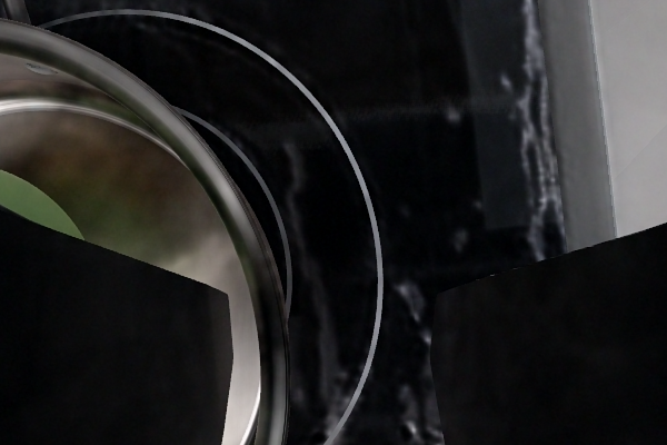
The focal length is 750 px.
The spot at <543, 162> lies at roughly 5 inches from the camera.
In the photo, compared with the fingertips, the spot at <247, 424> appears lower.
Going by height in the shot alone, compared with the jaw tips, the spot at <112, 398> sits lower.
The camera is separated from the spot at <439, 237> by 5 inches.
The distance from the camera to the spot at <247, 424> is 5 inches.
